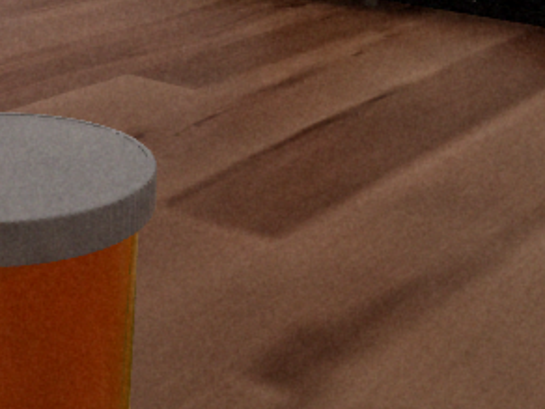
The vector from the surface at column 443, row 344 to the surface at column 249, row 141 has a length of 141 mm.
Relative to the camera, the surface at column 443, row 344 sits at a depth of 266 mm.
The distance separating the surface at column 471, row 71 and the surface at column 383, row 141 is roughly 107 mm.
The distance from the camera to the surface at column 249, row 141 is 389 mm.
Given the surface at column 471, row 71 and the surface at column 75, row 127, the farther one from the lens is the surface at column 471, row 71.
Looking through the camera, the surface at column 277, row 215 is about 329 mm away.
